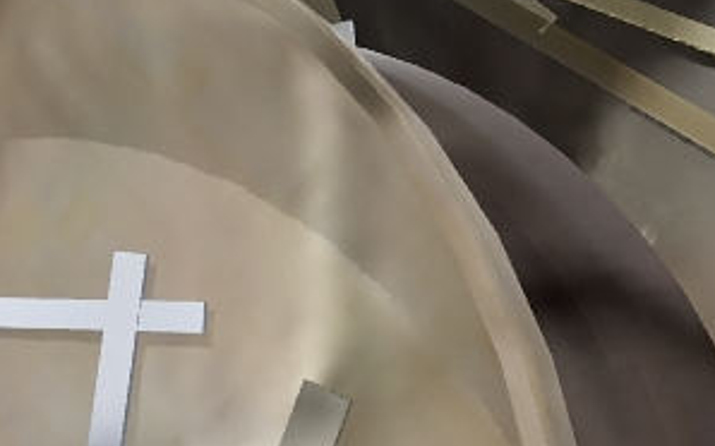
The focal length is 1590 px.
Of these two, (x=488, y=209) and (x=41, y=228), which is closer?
(x=488, y=209)

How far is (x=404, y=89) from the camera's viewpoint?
7.28 inches

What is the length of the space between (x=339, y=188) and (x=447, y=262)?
1.6 cm

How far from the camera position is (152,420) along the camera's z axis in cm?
18.5

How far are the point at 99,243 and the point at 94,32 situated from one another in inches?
1.01

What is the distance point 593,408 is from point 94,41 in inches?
2.95

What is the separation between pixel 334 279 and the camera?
17.6cm

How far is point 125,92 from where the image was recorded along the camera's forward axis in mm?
191

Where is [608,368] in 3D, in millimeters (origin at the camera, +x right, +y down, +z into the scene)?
(26, 15, 166)

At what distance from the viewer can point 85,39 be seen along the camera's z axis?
0.193 meters

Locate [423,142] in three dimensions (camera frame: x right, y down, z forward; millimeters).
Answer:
(6, -7, 143)

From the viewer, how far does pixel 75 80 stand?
7.64 inches

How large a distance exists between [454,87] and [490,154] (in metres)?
0.022

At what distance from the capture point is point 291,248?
0.587 feet

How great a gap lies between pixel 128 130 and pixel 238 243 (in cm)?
2.1

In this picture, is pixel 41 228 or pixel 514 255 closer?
pixel 514 255

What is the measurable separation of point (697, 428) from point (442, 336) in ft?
0.093

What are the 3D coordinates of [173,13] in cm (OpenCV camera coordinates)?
(-2.1, -2.4, 18.5)

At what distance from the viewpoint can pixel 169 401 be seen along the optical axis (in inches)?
7.24

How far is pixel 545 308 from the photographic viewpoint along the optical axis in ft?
0.551

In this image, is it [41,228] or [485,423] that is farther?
[41,228]
